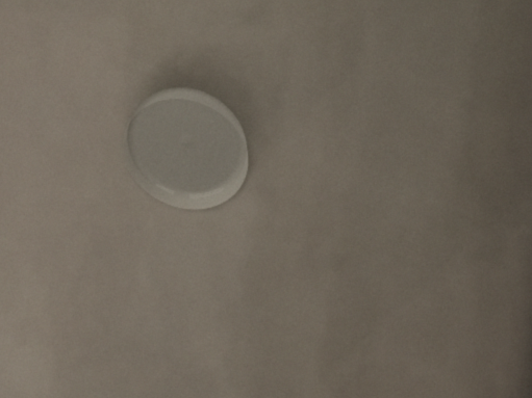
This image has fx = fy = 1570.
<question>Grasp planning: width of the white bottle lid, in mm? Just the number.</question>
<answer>29</answer>
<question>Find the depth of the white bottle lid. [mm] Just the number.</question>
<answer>353</answer>
